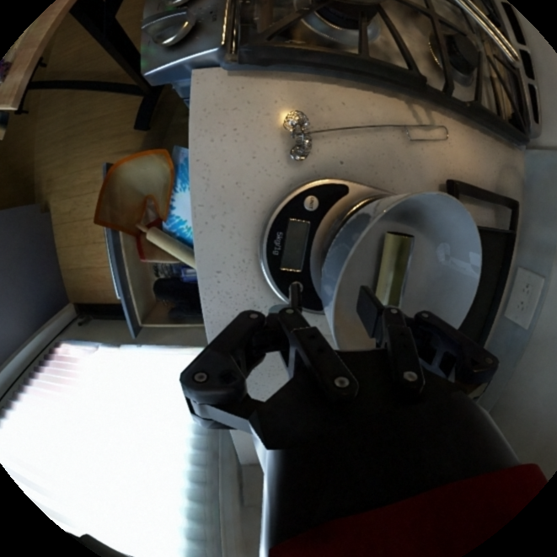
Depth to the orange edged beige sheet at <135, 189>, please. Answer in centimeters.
78.0 centimeters

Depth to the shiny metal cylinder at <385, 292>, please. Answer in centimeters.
22.0 centimeters

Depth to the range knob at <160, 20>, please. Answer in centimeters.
11.0 centimeters

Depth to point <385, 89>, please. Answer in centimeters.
20.6 centimeters

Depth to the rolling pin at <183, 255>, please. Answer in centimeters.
81.4 centimeters

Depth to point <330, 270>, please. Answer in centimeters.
18.4 centimeters

